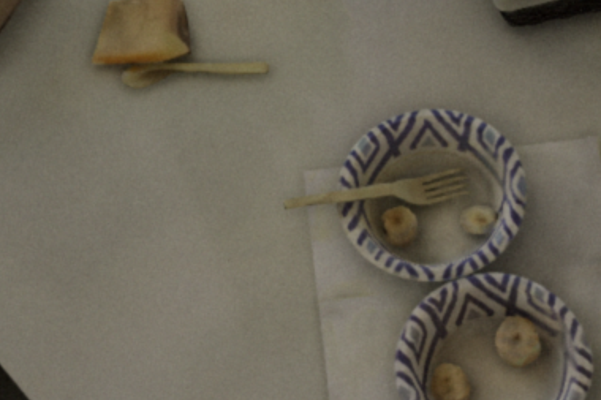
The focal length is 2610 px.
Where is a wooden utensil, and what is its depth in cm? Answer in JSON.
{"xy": [143, 75], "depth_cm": 215.2}
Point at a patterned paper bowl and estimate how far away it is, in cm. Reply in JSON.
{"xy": [468, 149], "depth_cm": 210.4}
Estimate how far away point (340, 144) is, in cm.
212.8
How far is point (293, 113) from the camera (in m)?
2.140
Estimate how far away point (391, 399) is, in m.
2.037
